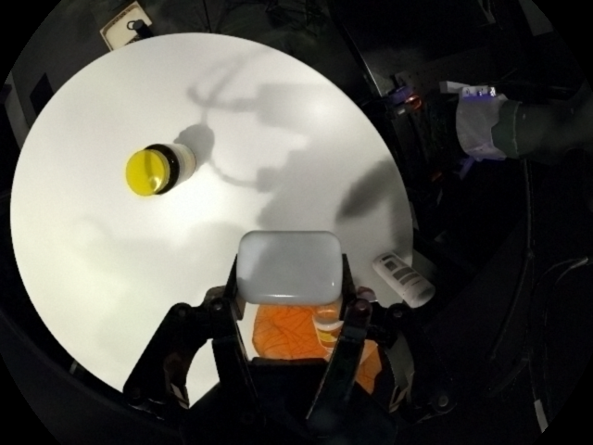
Tell me the distance between the point at <286, 47> and the white bottle @ <399, 274>. Say it as you would aloud.
=> one thousand three hundred fifty-seven millimetres
Work out how far the white bottle @ <399, 274> is from the camera's viewpoint. Say it as you would aloud.
=> three hundred seven millimetres
closer one? the point at <286, 47> / the point at <174, 92>
=> the point at <174, 92>
Tell me the distance between the camera and the small container @ <262, 262>. Say it as you would aloud.
=> one hundred twelve millimetres
If you measured straight from the small container @ <262, 262> to the point at <163, 207> with a ruler, what would you get? Say it as you would aloud.
=> two hundred twenty-seven millimetres
Tell me by how much the point at <87, 269> is farther from the camera than the point at <148, 119>. Say it as you would aloud.
=> thirty-seven millimetres
